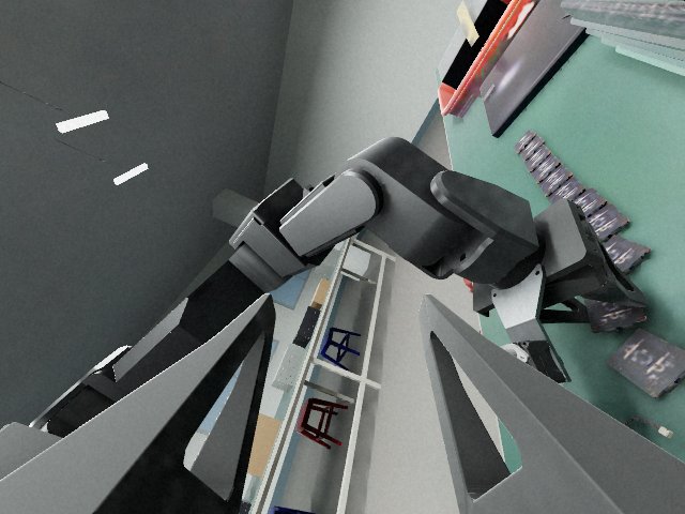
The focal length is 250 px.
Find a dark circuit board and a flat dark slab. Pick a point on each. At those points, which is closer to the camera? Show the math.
Dark circuit board: at (643, 365), depth ≈ 18.9 cm
Flat dark slab: at (538, 56), depth ≈ 51.4 cm
Comparison: 18.9 < 51.4
Closer: dark circuit board
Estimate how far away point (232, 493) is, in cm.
7.3
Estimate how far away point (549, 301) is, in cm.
19.3
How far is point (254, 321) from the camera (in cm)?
8.5
